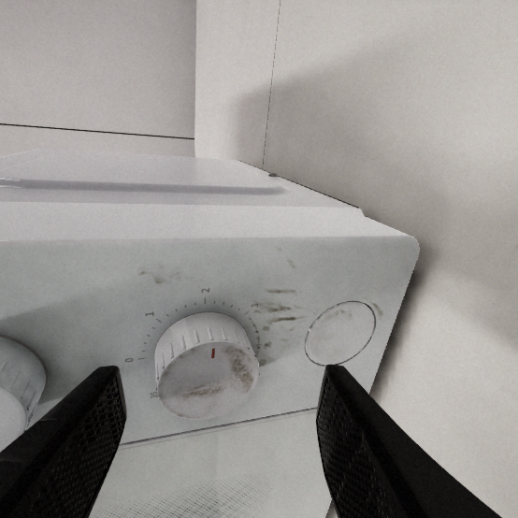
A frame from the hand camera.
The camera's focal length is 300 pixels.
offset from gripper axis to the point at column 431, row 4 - right 0.09 m, up 0.13 m
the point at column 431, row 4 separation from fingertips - 0.19 m
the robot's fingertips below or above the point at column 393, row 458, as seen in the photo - above
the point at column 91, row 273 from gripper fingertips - 0.06 m
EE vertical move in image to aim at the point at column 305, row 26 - up
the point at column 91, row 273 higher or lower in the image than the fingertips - higher
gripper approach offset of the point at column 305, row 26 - 0.23 m
